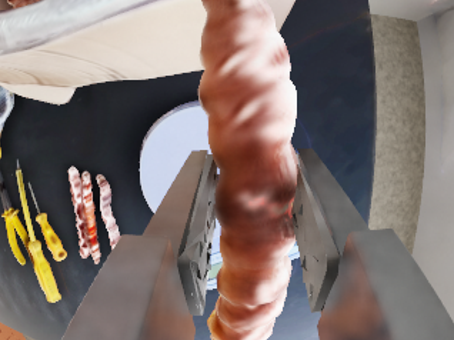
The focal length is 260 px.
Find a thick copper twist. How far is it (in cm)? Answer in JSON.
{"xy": [249, 219], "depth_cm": 5.7}
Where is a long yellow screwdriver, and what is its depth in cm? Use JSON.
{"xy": [40, 260], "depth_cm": 32.4}
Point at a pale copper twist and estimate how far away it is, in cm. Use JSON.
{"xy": [110, 227], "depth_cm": 30.9}
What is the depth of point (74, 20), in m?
0.096
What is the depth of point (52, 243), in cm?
31.4
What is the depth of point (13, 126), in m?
0.296
